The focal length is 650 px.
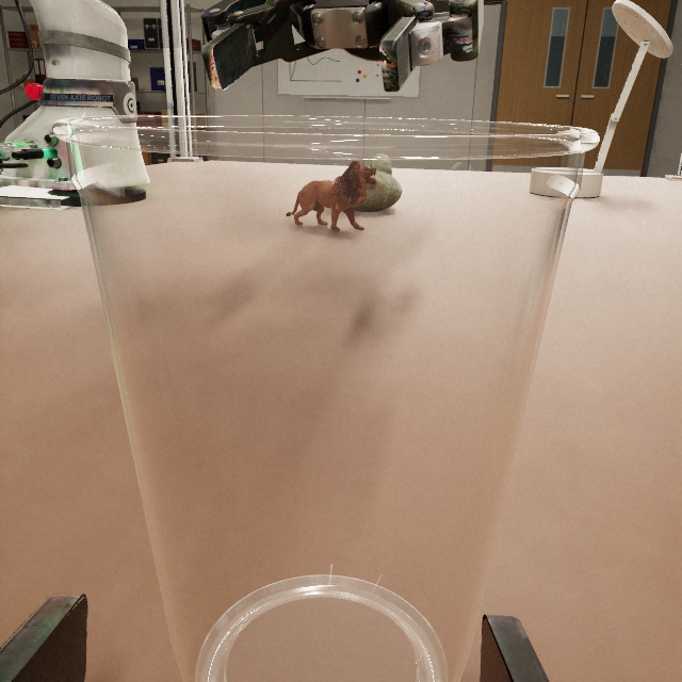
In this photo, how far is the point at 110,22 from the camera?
0.857 meters

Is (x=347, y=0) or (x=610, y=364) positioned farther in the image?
(x=610, y=364)

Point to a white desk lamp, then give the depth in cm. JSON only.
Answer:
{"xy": [633, 18], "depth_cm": 97.8}

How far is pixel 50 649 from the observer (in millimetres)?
122

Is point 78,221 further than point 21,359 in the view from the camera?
Yes

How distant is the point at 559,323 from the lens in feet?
1.502

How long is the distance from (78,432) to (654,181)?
1343 mm

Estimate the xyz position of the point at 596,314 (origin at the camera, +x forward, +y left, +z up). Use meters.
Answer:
(0.478, -0.188, 0.019)

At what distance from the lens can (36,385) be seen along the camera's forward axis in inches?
13.54

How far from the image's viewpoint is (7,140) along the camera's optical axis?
2.979 feet

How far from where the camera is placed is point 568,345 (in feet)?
1.364

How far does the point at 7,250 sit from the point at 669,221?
2.661 feet

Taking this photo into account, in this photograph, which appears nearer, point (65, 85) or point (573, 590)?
point (573, 590)

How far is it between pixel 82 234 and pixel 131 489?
0.534 meters

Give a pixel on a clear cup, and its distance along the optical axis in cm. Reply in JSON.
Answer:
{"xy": [353, 389], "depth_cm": 9.6}

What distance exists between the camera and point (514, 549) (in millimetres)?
225

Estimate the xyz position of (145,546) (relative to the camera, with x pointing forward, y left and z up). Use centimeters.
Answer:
(22.3, 6.7, -7.0)

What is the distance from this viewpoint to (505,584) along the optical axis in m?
0.208

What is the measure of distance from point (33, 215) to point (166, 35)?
84.5cm
